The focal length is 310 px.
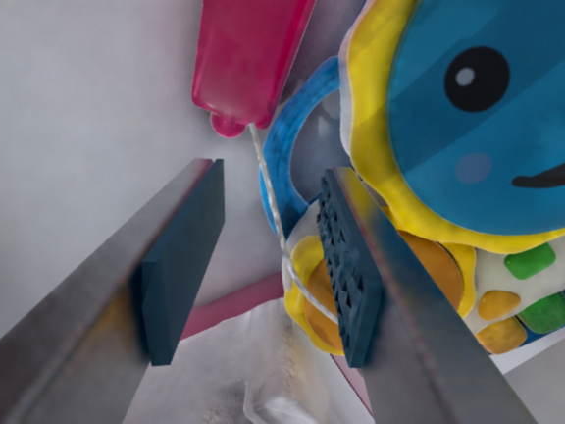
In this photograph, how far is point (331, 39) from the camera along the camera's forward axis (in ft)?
0.433

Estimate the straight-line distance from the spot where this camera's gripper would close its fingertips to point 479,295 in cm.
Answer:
10.0

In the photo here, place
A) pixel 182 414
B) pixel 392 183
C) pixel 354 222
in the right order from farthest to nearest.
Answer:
pixel 182 414 > pixel 392 183 > pixel 354 222

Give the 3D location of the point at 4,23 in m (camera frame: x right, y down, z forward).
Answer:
(-0.116, -0.079, 0.131)

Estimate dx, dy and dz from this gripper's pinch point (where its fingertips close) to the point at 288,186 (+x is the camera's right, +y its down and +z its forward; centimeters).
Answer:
(0.6, -0.5, 3.8)

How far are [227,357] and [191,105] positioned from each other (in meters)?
0.115

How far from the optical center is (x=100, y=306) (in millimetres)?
35

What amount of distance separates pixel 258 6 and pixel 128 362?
0.110 meters

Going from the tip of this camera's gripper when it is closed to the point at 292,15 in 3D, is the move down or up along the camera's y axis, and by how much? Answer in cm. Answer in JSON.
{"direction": "up", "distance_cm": 6.1}

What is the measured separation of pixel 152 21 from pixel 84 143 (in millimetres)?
66

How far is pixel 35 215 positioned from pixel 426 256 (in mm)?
192

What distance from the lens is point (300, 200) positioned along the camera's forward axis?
136 mm

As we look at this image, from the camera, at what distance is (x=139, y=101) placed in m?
0.143

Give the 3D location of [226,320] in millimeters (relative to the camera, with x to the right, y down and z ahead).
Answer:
(-29, 56, 163)

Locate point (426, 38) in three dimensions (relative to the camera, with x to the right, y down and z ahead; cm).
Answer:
(3.5, -4.3, 7.7)

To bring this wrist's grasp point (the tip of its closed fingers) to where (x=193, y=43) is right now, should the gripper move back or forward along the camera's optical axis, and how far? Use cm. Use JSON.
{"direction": "forward", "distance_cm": 3.9}

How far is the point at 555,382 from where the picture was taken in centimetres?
103.0

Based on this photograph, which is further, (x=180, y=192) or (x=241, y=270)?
(x=241, y=270)

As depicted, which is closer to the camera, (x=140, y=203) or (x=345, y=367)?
(x=140, y=203)

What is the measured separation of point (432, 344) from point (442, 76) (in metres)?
0.071

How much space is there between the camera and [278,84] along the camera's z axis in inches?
4.66

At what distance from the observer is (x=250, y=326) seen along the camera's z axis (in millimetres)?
150

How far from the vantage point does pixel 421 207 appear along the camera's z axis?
0.329ft

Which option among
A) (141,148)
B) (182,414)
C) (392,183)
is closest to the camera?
(392,183)

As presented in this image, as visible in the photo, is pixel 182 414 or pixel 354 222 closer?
pixel 354 222

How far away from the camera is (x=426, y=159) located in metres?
0.088

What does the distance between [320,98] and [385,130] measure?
0.123 feet
